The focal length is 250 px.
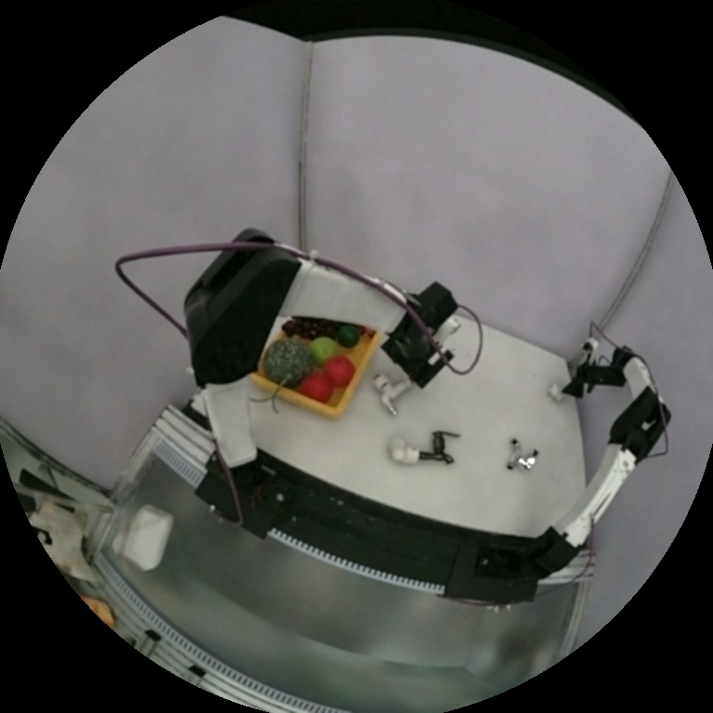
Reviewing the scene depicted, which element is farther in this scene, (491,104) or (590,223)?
(590,223)

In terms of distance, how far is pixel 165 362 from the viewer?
0.50m

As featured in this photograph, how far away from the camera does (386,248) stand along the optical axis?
0.81 m

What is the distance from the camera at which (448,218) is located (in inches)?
25.99

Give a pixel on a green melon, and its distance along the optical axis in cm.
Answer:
(281, 357), 52.2 cm

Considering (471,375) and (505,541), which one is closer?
(505,541)

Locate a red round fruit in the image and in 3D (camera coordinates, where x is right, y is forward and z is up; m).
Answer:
(345, 371), at (-0.024, 0.560, -0.034)

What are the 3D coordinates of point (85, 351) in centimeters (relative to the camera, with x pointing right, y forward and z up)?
(-50.9, 27.8, 1.0)

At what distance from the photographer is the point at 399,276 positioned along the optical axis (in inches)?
34.27

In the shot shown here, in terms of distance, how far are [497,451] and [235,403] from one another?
0.58 metres

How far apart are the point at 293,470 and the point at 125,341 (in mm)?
459

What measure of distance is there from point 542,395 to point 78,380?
46.89 inches

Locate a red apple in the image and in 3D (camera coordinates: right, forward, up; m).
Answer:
(313, 391), at (-0.092, 0.529, -0.074)

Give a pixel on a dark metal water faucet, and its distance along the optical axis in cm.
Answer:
[439,444], 50.8 cm

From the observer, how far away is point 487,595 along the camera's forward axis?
293 millimetres

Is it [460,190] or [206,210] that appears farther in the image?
[460,190]

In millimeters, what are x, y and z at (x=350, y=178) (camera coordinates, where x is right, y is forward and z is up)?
(-19, 676, 573)

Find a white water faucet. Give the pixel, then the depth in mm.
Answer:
(380, 382), 608 mm

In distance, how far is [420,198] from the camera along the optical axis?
0.65 meters

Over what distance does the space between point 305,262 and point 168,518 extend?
1.838ft

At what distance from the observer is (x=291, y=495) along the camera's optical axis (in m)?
0.43

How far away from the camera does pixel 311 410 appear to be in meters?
0.58

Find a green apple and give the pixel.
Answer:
[328,347]
